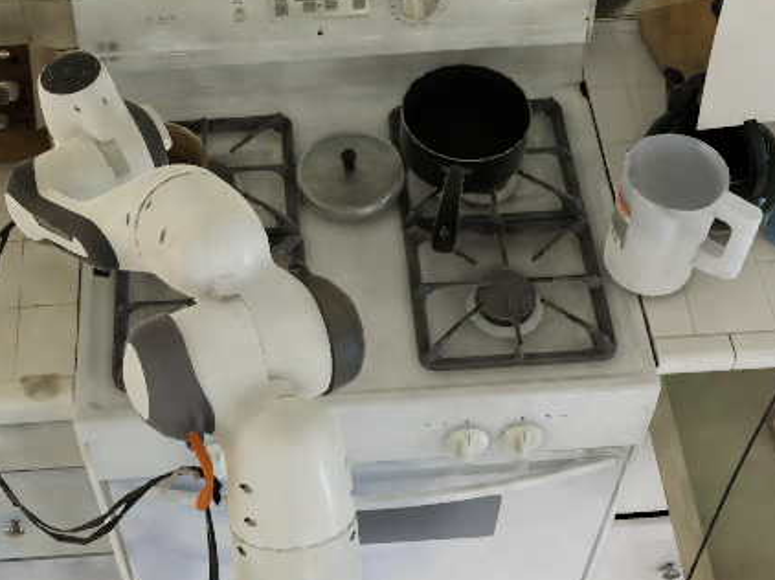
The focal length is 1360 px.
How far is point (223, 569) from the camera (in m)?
2.093
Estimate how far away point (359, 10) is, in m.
1.939
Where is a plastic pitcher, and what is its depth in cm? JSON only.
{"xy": [647, 241], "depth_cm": 175.3}
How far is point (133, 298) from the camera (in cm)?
189.0
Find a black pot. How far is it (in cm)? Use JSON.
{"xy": [441, 131], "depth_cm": 200.2}
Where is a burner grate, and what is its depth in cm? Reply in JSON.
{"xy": [432, 362], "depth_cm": 179.0}
